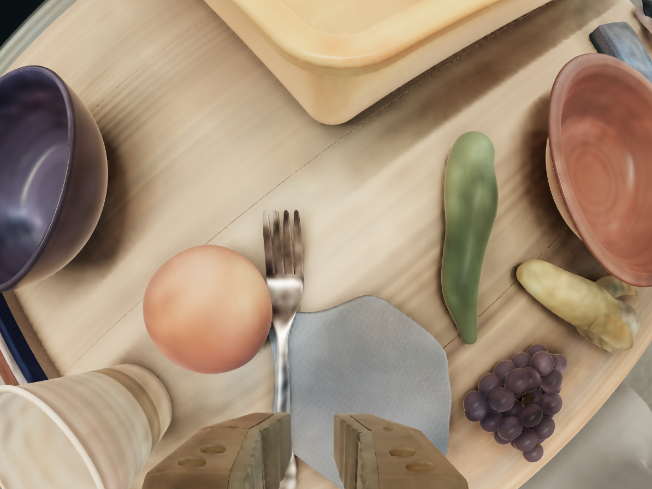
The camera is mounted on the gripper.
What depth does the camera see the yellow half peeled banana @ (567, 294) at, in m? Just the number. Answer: 0.193
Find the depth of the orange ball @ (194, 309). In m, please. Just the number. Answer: 0.151
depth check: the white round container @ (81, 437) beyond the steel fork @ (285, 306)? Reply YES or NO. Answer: NO.
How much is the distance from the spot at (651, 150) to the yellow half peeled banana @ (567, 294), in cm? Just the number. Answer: 15.2
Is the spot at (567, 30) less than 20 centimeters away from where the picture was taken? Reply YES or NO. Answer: NO.
